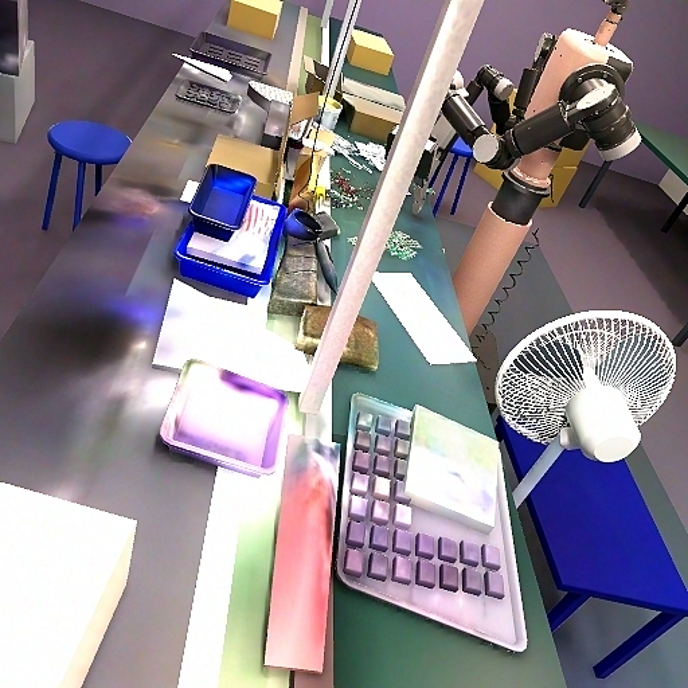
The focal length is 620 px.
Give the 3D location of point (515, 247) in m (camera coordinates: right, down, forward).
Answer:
(0.571, -0.320, 2.063)

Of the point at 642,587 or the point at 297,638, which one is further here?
the point at 642,587

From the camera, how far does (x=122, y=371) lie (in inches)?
46.42

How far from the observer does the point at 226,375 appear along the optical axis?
3.919 feet

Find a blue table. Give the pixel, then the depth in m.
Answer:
[598, 513], 1.726 m

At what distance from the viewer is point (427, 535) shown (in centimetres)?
108.0

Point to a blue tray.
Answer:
(215,208)

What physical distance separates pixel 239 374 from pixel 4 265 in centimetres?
162.7

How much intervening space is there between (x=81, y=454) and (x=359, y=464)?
1.586 ft

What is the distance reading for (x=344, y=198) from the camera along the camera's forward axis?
2065mm

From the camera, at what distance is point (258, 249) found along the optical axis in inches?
59.77

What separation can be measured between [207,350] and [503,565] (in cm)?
70.4

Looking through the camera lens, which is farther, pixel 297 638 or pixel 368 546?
pixel 368 546

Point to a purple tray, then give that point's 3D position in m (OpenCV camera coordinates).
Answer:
(206,429), at (-0.251, 0.156, 1.129)

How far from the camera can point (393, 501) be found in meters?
1.135

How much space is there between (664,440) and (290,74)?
7.968 ft

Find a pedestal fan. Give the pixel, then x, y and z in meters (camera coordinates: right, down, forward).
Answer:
(616, 429), at (0.568, 0.178, 1.291)

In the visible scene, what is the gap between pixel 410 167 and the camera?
924 millimetres

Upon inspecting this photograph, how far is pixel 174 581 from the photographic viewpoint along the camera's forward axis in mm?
901

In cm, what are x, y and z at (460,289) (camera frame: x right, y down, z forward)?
(40.9, -19.2, 217.8)

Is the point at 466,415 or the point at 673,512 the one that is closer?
the point at 466,415

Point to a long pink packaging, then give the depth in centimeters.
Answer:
(292, 637), 87.1 centimeters
